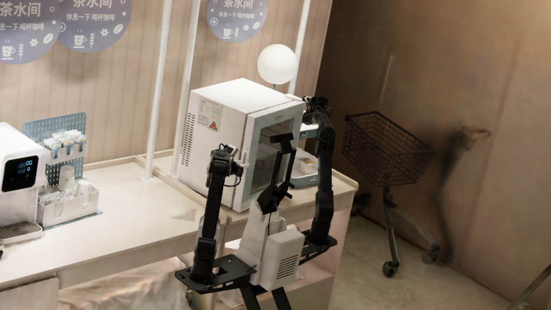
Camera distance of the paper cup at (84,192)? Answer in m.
around 3.67 m
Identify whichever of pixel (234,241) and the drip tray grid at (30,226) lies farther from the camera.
pixel (234,241)
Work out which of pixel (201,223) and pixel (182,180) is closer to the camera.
pixel (201,223)
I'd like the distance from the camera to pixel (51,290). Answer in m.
around 3.34 m
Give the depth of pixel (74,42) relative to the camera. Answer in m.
around 3.71 m
